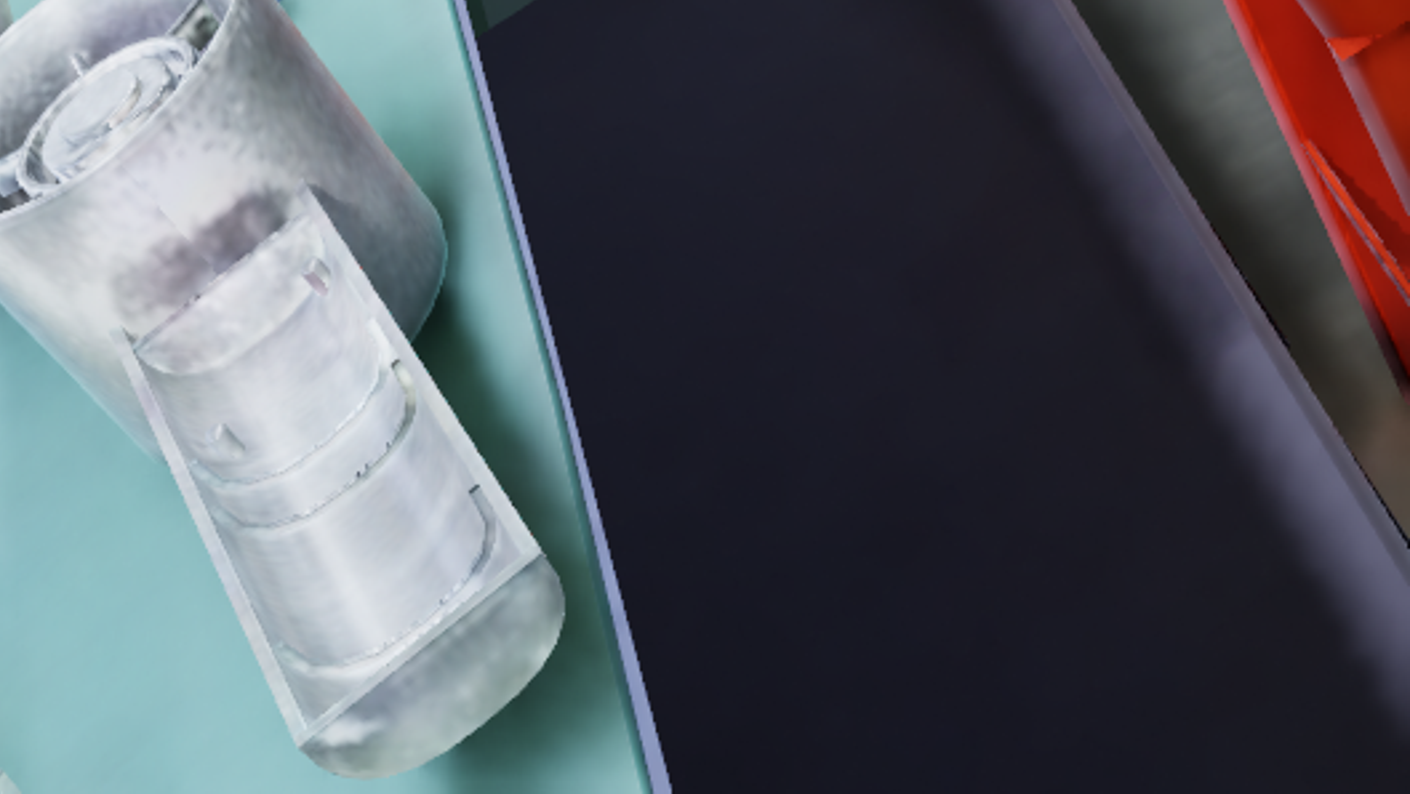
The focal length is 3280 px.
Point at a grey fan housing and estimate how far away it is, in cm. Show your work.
Position in the image: (217, 123)
Edges: (141, 449), (443, 232)
Span in the image = √((443 − 141)² + (449 − 232)²) = 372 px
True span ≈ 4.9 cm
Depth = focal length × true span ÷ span in the image = 3280 × 4.9 ÷ 372 = 43.2 cm
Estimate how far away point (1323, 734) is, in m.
0.859
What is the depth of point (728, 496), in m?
1.072
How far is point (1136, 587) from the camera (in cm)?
93.7
